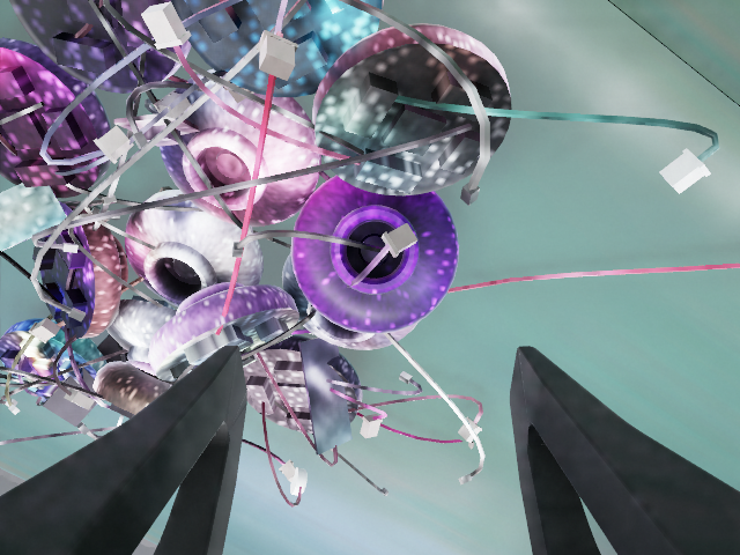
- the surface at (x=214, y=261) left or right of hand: left
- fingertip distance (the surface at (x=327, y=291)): 3.5 centimeters
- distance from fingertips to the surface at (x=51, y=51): 10.5 centimeters
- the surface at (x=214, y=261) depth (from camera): 17.1 centimeters
